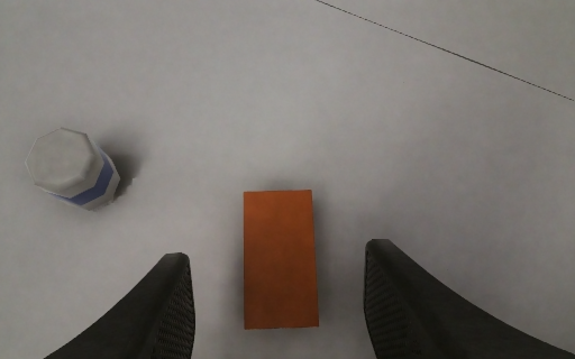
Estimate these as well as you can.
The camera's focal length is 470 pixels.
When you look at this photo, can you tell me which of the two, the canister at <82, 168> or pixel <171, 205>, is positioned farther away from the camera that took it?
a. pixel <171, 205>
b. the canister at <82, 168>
a
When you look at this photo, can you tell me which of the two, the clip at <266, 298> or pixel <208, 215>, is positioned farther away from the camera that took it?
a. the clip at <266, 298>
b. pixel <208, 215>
b
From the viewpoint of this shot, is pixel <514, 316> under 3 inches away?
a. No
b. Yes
a
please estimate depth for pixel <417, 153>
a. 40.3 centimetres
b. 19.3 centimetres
b
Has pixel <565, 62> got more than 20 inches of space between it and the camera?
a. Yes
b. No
b
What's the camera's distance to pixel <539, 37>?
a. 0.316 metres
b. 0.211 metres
b
